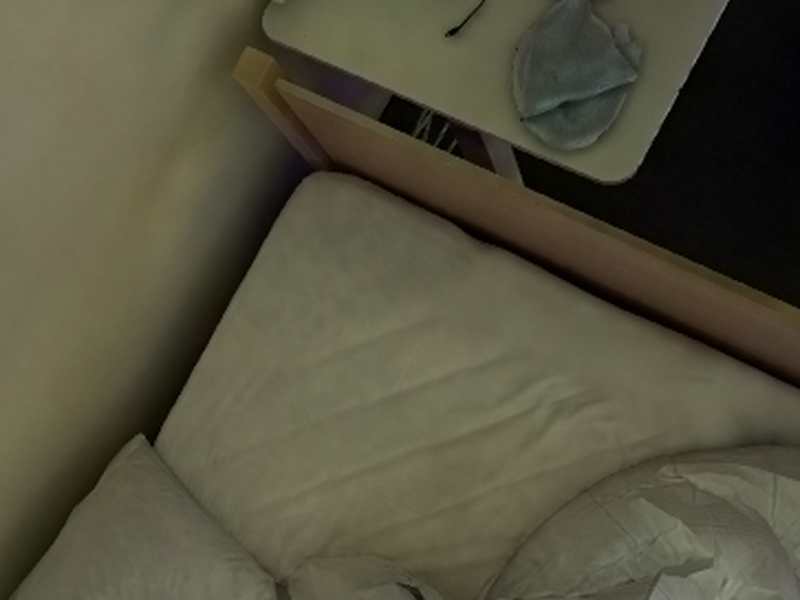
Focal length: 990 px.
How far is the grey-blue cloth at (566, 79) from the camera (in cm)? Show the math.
Real size ≈ 21.0 cm
Endpoints: (532, 131), (604, 24)
Size in the image = √((604 - 532)² + (131 - 24)²) = 129 px
Depth = focal length × real size / size in the image = 990 × 21.0 / 129 = 161.2 cm
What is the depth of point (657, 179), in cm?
247.6
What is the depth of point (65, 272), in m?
1.714
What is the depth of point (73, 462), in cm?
204.4
